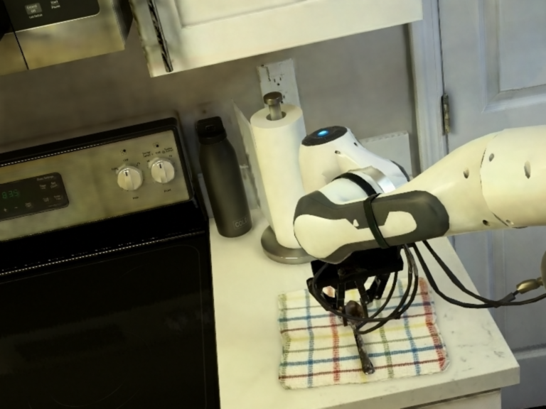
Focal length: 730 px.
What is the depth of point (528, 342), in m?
2.04
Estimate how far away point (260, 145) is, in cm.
140.9
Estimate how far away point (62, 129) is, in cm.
157.9
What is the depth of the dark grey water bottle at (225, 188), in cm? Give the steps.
Real size ≈ 8.0 cm
Edges: (207, 193), (243, 184)
Apparent size = √((243 − 207)² + (193 − 184)²) = 37 px
Depth = focal length × real size / apparent size = 730 × 8.0 / 37 = 157.8 cm
